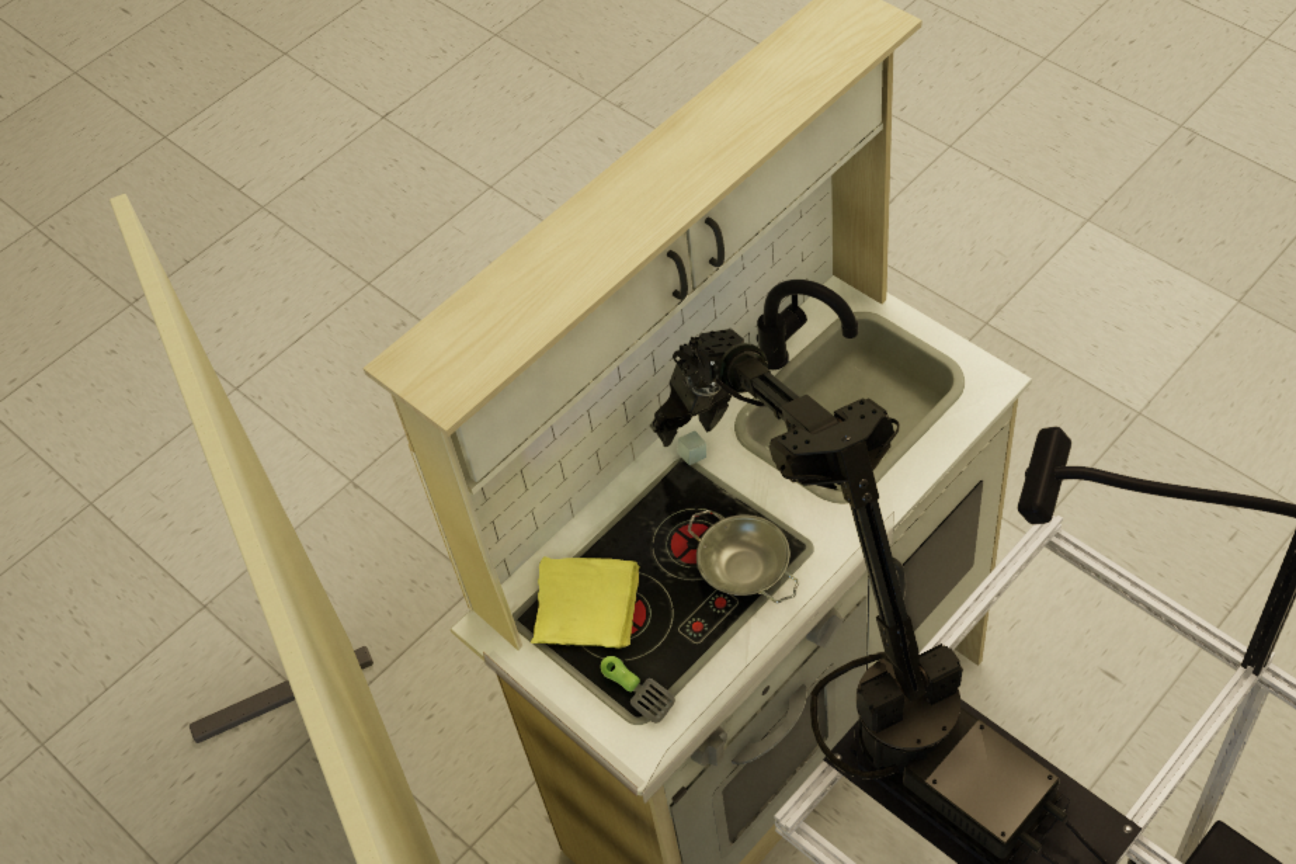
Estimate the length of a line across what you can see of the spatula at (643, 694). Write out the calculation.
Physical span ≈ 8.6 cm
Edge pixels: (601, 662), (667, 712)
Span in the image = √((667 - 601)² + (712 - 662)²) = 83 px
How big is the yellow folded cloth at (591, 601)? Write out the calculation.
Physical span ≈ 10.2 cm
Edge pixels: (538, 599), (634, 604)
Span in the image = √((634 - 538)² + (604 - 599)²) = 96 px
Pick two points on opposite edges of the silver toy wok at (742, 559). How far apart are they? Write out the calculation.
Physical span ≈ 8.9 cm
Edge pixels: (735, 595), (751, 515)
Span in the image = √((751 - 735)² + (595 - 515)²) = 82 px
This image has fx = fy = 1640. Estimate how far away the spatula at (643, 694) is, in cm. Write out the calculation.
Depth = focal length · physical span / span in the image = 1640 · 8.6 / 83 = 169.9 cm
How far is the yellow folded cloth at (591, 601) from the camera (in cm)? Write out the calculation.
Depth = focal length · physical span / span in the image = 1640 · 10.2 / 96 = 174.2 cm
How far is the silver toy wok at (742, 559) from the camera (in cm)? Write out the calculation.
Depth = focal length · physical span / span in the image = 1640 · 8.9 / 82 = 178.0 cm
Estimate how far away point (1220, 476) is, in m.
2.595
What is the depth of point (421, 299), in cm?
292.3
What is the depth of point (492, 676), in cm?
246.5
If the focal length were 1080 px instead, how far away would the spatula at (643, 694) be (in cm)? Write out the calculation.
Depth = focal length · physical span / span in the image = 1080 · 8.6 / 83 = 111.9 cm
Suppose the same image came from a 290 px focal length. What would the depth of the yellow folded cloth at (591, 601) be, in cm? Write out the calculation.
Depth = focal length · physical span / span in the image = 290 · 10.2 / 96 = 30.8 cm
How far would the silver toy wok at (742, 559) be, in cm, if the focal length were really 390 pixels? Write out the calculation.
Depth = focal length · physical span / span in the image = 390 · 8.9 / 82 = 42.3 cm
